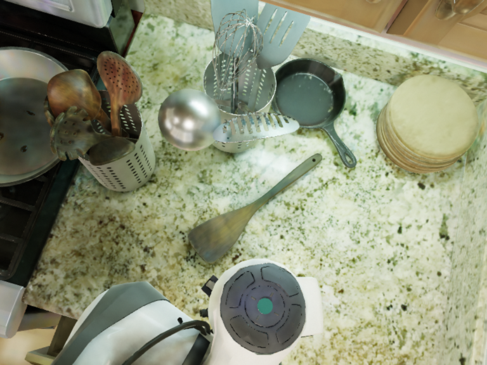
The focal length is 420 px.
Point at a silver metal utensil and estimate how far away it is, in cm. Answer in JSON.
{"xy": [220, 87], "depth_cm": 71.8}
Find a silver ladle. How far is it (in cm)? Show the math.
Position in the image: (199, 121)
Opposite edges: (181, 149), (200, 91)
Size in pixels = √((200 − 181)² + (149 − 91)²) = 61 px
True size ≈ 8.7 cm
Depth = focal length × true size ÷ size in pixels = 420 × 8.7 ÷ 61 = 59.9 cm
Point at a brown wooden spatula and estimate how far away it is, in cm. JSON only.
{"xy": [217, 234], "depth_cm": 77.3}
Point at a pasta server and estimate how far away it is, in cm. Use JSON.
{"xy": [70, 122], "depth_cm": 59.3}
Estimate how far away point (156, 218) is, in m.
0.783
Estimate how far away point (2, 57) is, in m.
0.777
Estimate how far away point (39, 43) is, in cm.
83.4
